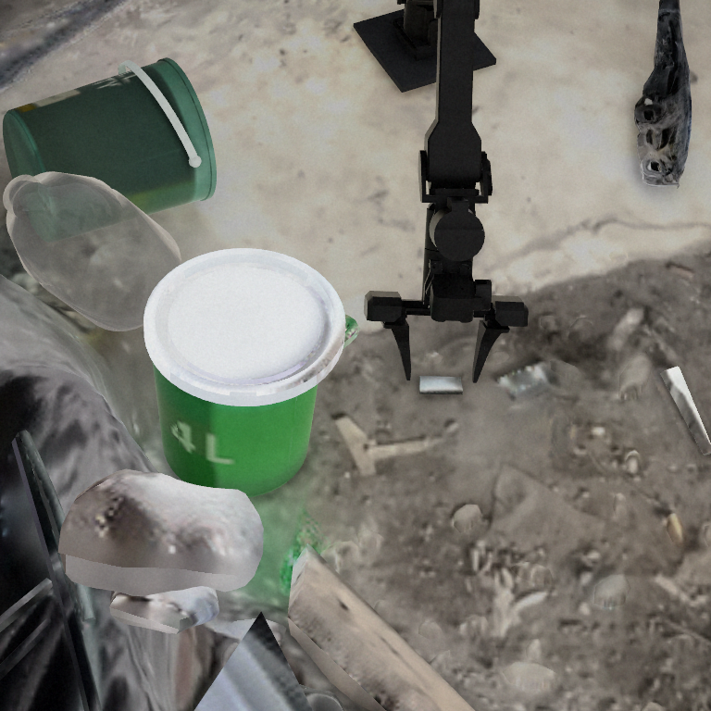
Question: The long thin strip located at column 679, row 392 — depth, in meters?
Answer: It's roughly 2.62 m from the lens.

Question: Depth order question: does the spot at column 200, row 339 come after the spot at column 685, row 94 going away from the camera? Write 1 for yes and 0 for no.
Answer: 0

Question: What's the camera's distance to the pale wooden plank located at column 327, row 624, in meters?
Answer: The camera is 2.29 m from the pale wooden plank located at column 327, row 624.

Question: Judging from the image, how far is the spot at column 200, row 339 from the small silvery slab located at column 449, row 382, in meters?
Answer: It comes to 0.37 m.

Question: Would you say the small silvery slab located at column 449, row 382 sits under 2 m away from the camera? Write 1 for yes and 0 for no.
Answer: 0

Question: how far is the spot at column 524, row 319 from the long thin strip located at column 679, row 392 in real life
Answer in meters.
Answer: About 0.21 m, straight-line.

Question: Depth reading at the spot at column 180, row 286, in meters?
Answer: The spot at column 180, row 286 sits about 2.42 m away.

Question: What's the distance to the spot at column 405, row 317 from the camera position, in meters?
Answer: 2.57 m or so.

